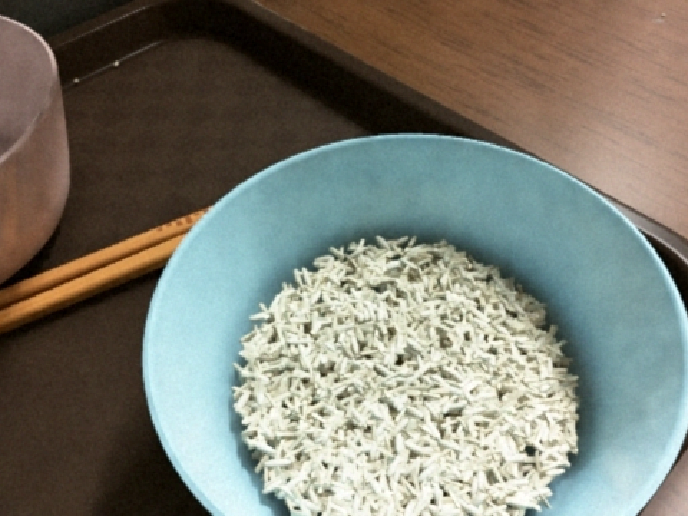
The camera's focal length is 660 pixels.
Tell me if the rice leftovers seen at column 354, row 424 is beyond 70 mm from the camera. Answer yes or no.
yes
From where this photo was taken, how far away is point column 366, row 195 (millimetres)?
about 194 mm
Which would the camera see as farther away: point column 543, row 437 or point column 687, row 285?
point column 687, row 285
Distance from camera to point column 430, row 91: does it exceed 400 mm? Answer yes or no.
no
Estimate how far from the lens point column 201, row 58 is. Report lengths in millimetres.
about 310 mm
